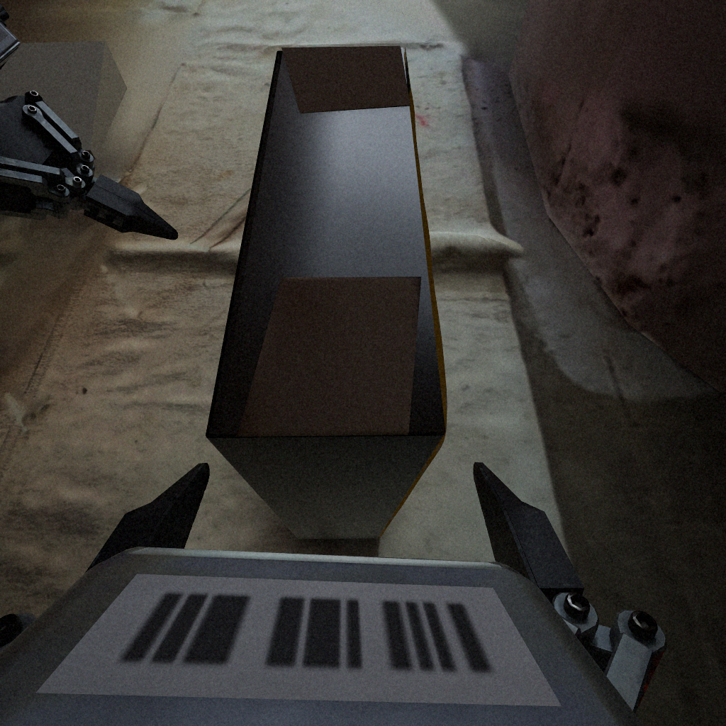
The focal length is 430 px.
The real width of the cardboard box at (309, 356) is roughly 9.5 cm.
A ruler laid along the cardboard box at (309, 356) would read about 34.2 cm.
